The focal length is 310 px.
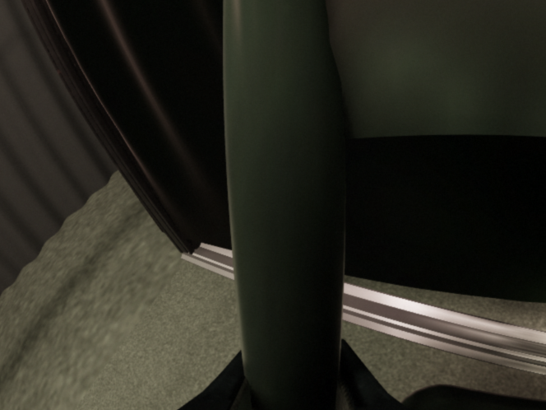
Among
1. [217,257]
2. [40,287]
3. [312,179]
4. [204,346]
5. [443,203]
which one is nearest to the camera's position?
[312,179]

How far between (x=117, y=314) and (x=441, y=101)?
111.2cm

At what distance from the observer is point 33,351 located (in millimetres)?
921

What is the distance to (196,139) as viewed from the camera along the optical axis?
23.22 inches

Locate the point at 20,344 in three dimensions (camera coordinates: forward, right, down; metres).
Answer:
(0.983, -1.133, 0.588)

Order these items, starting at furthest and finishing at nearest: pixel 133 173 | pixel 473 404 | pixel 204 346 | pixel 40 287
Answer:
pixel 40 287, pixel 133 173, pixel 204 346, pixel 473 404

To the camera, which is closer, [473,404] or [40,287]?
[473,404]

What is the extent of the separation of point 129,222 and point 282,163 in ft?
4.93

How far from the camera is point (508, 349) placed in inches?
17.44

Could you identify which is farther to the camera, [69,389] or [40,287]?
[40,287]

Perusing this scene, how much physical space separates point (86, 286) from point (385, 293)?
1.14 metres

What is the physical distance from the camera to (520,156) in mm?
300

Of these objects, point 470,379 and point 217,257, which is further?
point 217,257

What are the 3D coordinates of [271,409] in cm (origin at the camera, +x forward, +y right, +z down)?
(5.8, -0.1, 4.4)

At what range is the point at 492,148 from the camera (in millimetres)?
313

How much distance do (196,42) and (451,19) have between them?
51.5cm

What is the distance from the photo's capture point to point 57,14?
20.56 inches

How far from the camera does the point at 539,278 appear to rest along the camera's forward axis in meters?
0.39

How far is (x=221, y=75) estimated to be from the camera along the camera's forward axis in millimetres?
485

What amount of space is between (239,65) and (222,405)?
0.06 meters

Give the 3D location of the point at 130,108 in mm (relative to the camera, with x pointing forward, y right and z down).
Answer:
(660, -333, -227)

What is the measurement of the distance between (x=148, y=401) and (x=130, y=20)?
84.0 centimetres

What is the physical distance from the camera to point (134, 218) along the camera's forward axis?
1396 mm
